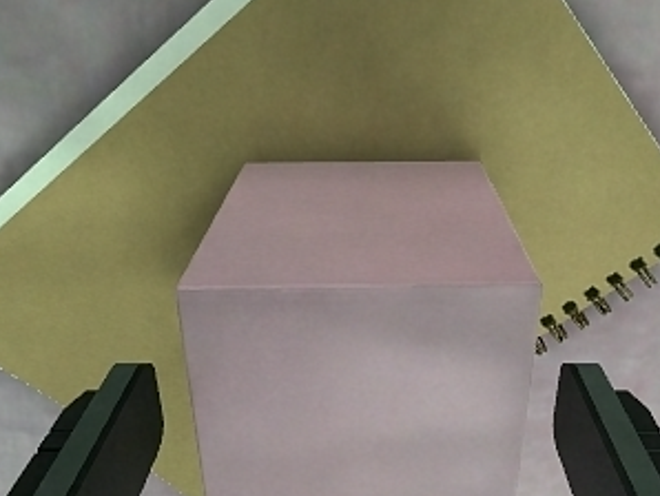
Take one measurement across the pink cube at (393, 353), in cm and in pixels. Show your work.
Actual size ≈ 6.8 cm
Edges: (183, 353), (533, 353)
Apparent size = 533 − 183 = 350 px
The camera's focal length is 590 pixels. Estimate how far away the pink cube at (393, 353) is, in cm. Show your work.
Depth = focal length × actual size / apparent size = 590 × 6.8 / 350 = 11.5 cm
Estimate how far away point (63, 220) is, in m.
0.177
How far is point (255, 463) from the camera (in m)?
0.125
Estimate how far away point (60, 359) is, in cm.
19.5
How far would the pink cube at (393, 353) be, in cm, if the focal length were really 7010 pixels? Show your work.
Depth = focal length × actual size / apparent size = 7010 × 6.8 / 350 = 136.2 cm
